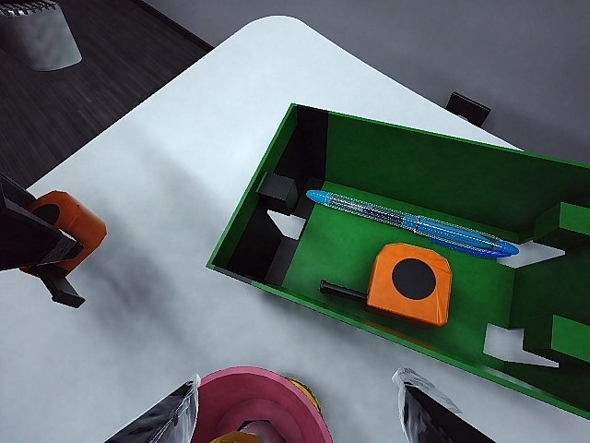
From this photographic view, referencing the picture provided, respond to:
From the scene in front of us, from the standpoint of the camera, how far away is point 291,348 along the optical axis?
199 mm

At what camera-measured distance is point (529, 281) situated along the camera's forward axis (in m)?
0.183

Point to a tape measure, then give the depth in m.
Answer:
(404,281), 0.180 m

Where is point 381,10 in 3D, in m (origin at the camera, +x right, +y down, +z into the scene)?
(0.183, -0.448, 0.618)

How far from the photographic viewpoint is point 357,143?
0.203m

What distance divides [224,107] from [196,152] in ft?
0.198

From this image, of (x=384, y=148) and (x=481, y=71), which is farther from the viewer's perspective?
(x=481, y=71)

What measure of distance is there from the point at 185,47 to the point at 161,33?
0.672ft

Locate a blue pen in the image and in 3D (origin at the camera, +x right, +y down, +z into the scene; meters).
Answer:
(353, 204), at (0.045, -0.013, 0.223)

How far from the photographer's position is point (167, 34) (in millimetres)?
1504

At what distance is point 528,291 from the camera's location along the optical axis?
18.1 cm

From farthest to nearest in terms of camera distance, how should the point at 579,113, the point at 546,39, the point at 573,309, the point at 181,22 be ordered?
1. the point at 181,22
2. the point at 579,113
3. the point at 546,39
4. the point at 573,309

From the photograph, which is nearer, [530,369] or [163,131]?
[530,369]

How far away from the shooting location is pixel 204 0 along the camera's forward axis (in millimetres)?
1110

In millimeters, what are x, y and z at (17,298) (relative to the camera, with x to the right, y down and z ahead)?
(-229, 63, 239)

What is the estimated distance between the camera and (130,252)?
0.802ft

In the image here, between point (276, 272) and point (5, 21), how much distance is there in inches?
7.26

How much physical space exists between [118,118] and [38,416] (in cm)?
137.3

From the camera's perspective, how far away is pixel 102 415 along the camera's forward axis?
19.5 cm
